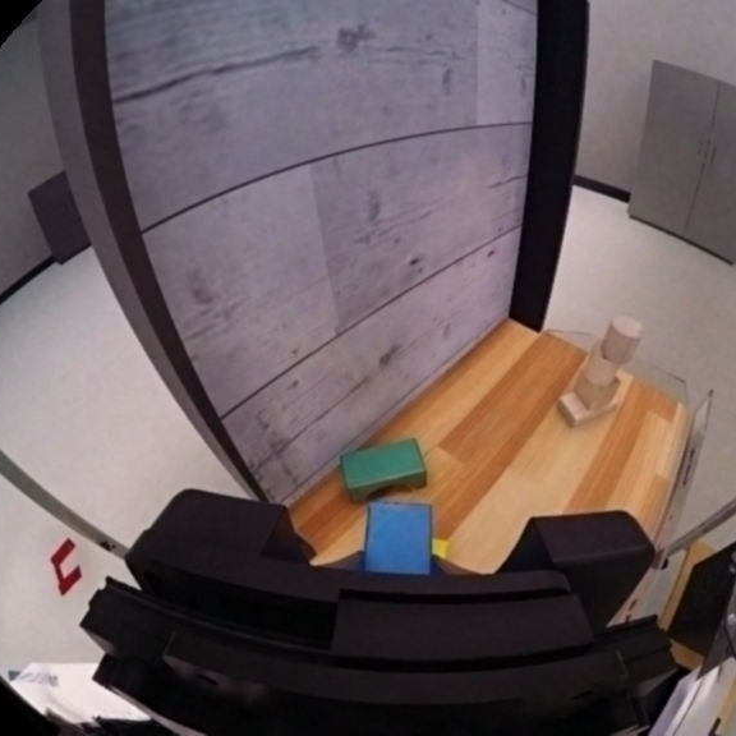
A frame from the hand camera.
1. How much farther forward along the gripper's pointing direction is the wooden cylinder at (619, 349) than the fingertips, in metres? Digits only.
0.131
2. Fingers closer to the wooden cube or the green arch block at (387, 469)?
green arch block
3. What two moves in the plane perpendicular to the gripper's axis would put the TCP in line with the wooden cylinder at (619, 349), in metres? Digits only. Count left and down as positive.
-0.169, -0.059
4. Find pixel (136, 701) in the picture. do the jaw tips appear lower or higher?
higher
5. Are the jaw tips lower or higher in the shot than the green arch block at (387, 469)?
lower
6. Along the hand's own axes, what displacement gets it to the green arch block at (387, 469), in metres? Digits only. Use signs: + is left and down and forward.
0.010, 0.026, 0.106
